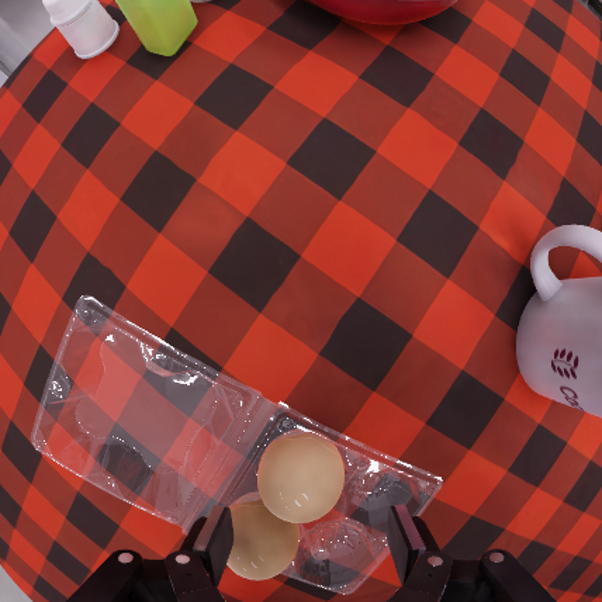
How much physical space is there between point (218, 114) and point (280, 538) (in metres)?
0.25

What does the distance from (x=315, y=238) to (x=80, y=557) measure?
0.33 m

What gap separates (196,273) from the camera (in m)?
0.21

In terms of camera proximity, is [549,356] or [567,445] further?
[567,445]

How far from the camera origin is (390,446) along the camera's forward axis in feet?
0.67

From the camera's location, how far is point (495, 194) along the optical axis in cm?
20.2

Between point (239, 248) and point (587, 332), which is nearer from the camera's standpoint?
point (587, 332)

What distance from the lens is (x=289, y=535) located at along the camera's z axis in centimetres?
15.8

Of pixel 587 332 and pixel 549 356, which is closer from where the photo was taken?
pixel 587 332

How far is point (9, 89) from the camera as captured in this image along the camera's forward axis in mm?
209

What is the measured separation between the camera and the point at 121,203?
207 millimetres

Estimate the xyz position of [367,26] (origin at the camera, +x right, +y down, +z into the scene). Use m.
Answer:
(0.048, -0.201, 0.202)

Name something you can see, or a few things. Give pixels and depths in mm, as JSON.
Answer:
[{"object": "egg", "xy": [300, 476], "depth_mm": 146}, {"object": "white shaker", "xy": [82, 35], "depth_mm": 180}]

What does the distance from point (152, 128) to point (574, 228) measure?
0.26 metres

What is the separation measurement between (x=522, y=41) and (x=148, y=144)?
1.024 ft

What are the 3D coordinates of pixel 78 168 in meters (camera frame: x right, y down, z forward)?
(-0.162, -0.091, 0.208)

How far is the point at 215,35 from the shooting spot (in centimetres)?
20.5

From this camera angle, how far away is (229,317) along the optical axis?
206 mm
